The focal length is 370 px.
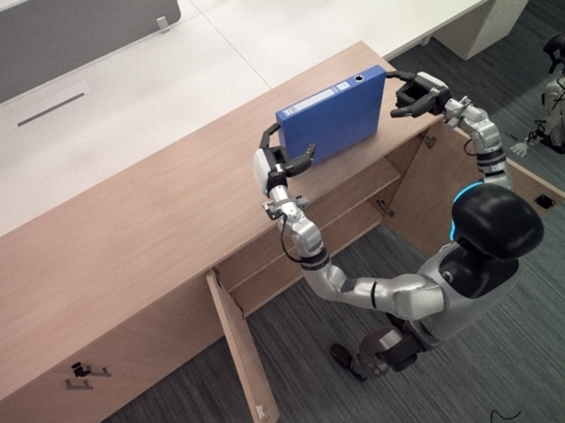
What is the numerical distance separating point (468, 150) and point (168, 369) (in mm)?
1460

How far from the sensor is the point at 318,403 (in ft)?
5.336

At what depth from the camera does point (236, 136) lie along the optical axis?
1.170 metres

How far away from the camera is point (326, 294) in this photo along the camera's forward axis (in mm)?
837

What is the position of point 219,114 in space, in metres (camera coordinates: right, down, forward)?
(-0.236, -0.365, 1.388)

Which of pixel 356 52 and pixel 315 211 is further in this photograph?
pixel 315 211

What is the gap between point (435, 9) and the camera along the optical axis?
1.603 metres

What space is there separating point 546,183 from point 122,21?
159.9 cm

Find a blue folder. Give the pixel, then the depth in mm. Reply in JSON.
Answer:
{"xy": [357, 104], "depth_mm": 1006}

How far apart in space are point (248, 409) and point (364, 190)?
1079 millimetres

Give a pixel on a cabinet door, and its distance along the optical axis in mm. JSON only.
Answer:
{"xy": [257, 403], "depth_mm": 899}

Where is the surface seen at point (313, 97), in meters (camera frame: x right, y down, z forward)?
(0.078, -0.290, 0.940)

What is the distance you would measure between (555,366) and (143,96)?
2.115m

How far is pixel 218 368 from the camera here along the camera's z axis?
5.580 feet

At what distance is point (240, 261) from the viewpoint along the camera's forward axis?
55.91 inches

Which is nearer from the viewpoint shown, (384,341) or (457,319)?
(457,319)

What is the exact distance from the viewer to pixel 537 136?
7.005ft

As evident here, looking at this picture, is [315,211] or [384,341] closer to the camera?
[384,341]

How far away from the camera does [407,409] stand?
1607 mm
